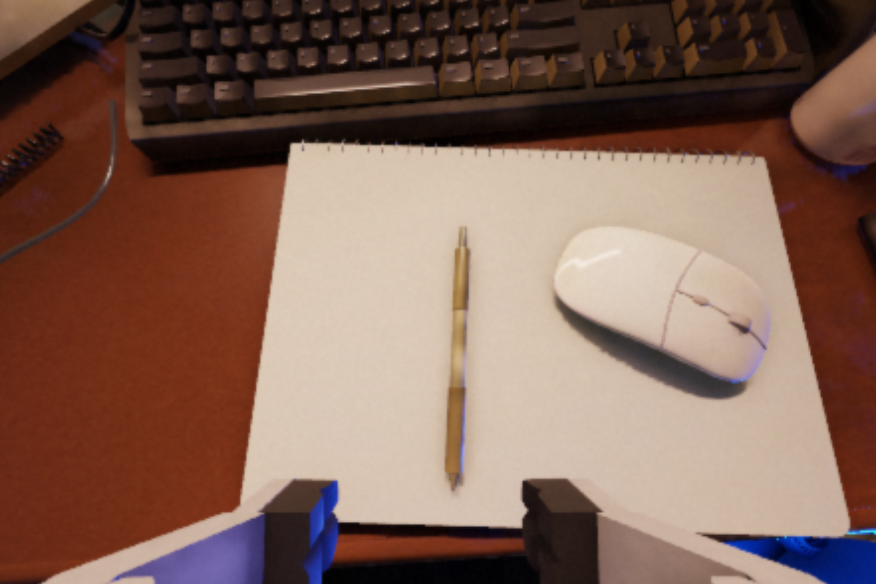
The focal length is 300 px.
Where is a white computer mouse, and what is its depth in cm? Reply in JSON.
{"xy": [614, 294], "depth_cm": 15.2}
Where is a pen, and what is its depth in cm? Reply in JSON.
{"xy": [453, 426], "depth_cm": 14.6}
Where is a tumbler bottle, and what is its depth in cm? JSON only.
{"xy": [863, 112], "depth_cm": 17.5}
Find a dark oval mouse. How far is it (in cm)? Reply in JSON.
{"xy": [837, 20], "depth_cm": 18.6}
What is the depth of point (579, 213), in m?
0.180
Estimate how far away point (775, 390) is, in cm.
15.7
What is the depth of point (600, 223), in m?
0.178
